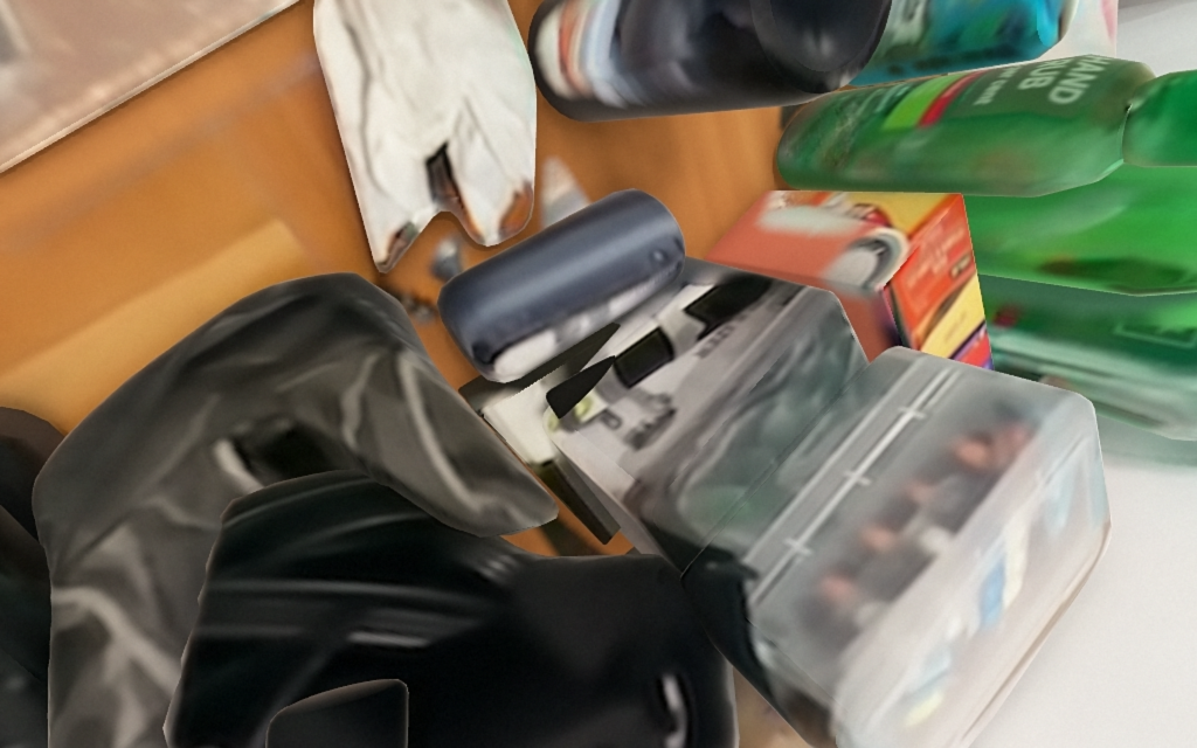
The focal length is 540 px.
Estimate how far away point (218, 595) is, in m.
0.12
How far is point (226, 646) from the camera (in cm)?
11.4
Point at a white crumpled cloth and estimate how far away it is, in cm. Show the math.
Location: (437, 92)
Opposite edges: (341, 139), (535, 88)
Span in the image = √((535 − 341)² + (139 − 88)²) = 201 px
Real span ≈ 7.1 cm
Depth = focal length × real span / span in the image = 540 × 7.1 / 201 = 19.1 cm
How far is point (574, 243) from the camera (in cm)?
20.3
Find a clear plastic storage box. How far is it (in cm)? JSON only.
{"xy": [867, 524], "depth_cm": 15.9}
